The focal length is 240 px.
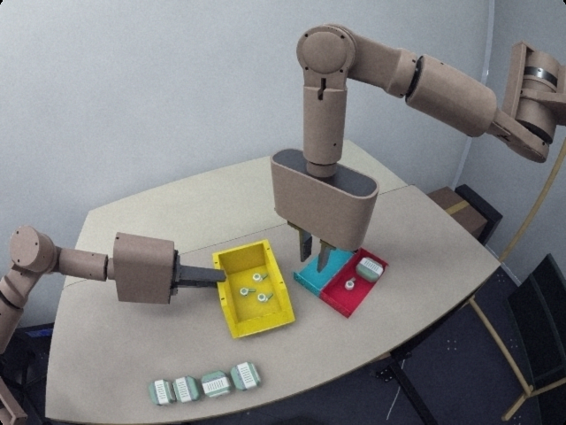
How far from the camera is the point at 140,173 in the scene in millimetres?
761

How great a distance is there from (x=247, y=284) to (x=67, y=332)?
19.72 inches

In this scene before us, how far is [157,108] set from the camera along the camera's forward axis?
25.74 inches

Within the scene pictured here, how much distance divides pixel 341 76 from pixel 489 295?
1.718 m

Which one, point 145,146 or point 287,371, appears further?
point 145,146

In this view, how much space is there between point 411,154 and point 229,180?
3.282ft

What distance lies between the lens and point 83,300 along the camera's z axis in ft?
1.499

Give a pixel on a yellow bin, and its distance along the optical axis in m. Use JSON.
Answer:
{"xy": [238, 320], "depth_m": 0.430}

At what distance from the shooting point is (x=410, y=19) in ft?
2.270

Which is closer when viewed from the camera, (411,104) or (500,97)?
(411,104)

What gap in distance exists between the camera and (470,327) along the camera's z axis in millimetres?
999

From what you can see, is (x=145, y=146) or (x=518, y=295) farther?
(x=518, y=295)

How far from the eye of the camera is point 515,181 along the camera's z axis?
3.305 ft

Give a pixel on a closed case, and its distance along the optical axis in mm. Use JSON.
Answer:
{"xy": [186, 394], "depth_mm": 302}

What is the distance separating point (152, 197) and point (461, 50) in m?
1.640

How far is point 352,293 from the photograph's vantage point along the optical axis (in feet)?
1.506

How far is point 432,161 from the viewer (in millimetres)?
1301

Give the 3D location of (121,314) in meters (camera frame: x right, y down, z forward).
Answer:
(-0.372, 0.235, 0.437)

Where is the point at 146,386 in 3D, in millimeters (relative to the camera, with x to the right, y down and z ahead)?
(-257, 327, 322)
